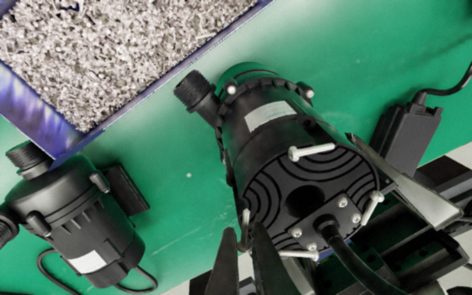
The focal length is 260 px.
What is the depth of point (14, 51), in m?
0.221
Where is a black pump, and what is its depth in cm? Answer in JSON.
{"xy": [99, 205], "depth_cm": 24.4}
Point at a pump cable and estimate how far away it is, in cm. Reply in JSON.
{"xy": [351, 262], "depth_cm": 9.6}
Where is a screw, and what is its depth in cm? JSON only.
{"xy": [241, 245], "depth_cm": 10.3}
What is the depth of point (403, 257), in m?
0.188
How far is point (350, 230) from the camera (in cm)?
12.3
